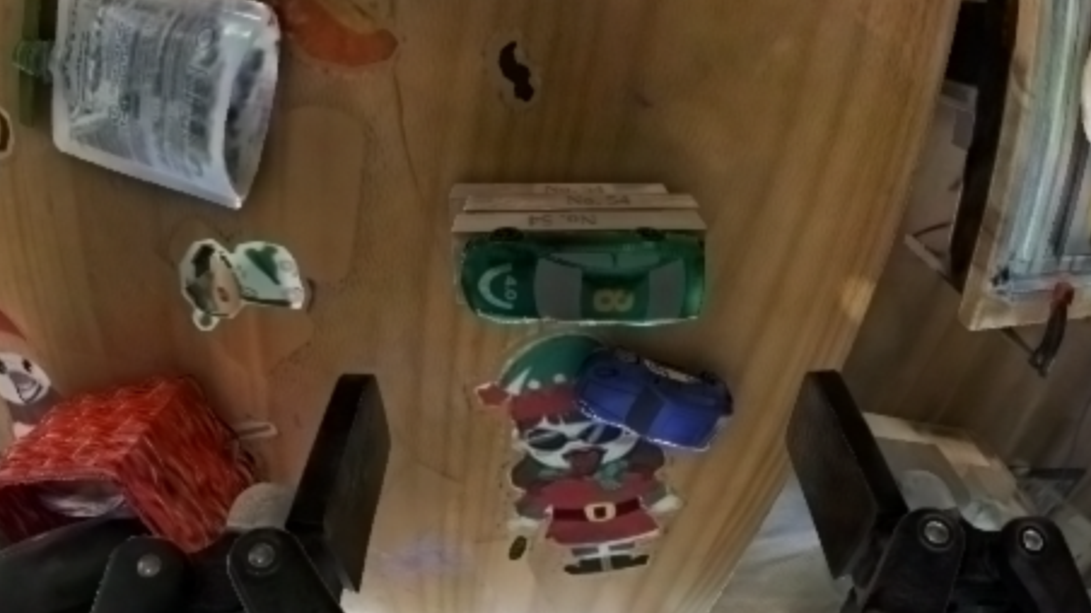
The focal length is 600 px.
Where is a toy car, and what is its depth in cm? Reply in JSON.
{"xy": [667, 273], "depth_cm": 16.2}
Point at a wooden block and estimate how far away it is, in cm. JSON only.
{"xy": [512, 201], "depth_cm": 19.4}
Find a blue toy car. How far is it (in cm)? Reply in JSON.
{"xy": [648, 384], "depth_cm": 22.9}
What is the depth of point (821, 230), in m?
0.223
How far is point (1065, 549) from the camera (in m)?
0.062
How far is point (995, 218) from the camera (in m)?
0.506
